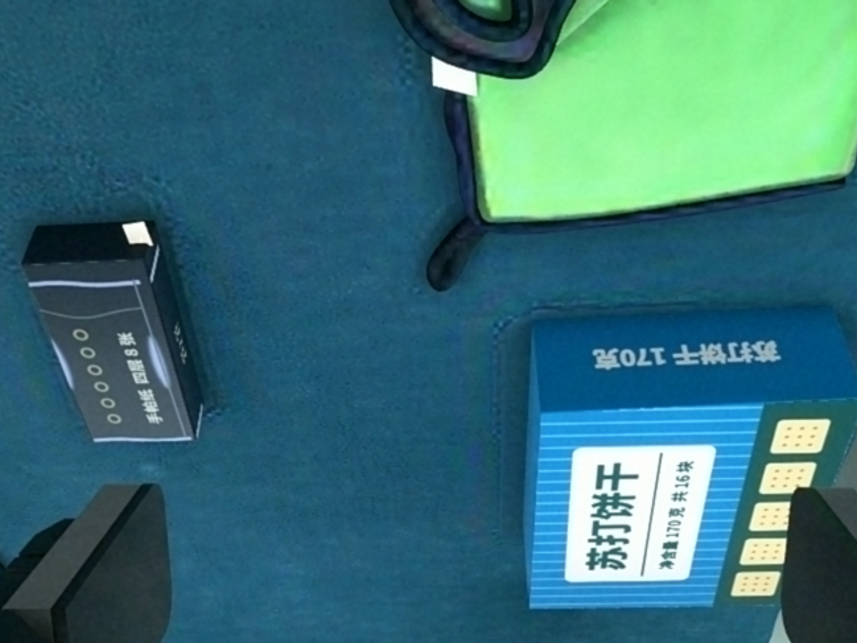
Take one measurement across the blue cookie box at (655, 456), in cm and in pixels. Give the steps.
Actual size ≈ 14.0 cm
Edges: (525, 459), (844, 454)
Size in pixels = √((844 − 525)² + (459 − 454)²) = 319 px
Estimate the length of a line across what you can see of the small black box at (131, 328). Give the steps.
Actual size ≈ 5.6 cm
Edges: (55, 349), (180, 315)
Size in pixels = √((180 − 55)² + (349 − 315)²) = 130 px
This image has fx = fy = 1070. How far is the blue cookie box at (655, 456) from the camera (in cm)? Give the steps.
Distance from the camera = focal length × actual size ÷ size in pixels = 1070 × 14.0 ÷ 319 = 47.0 cm
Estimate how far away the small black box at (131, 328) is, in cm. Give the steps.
Distance from the camera = focal length × actual size ÷ size in pixels = 1070 × 5.6 ÷ 130 = 46.1 cm
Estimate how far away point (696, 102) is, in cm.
39.3
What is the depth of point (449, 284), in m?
0.467
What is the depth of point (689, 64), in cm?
38.2
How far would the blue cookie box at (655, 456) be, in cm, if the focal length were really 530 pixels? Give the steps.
Distance from the camera = focal length × actual size ÷ size in pixels = 530 × 14.0 ÷ 319 = 23.3 cm
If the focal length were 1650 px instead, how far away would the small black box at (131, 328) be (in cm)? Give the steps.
Distance from the camera = focal length × actual size ÷ size in pixels = 1650 × 5.6 ÷ 130 = 71.1 cm
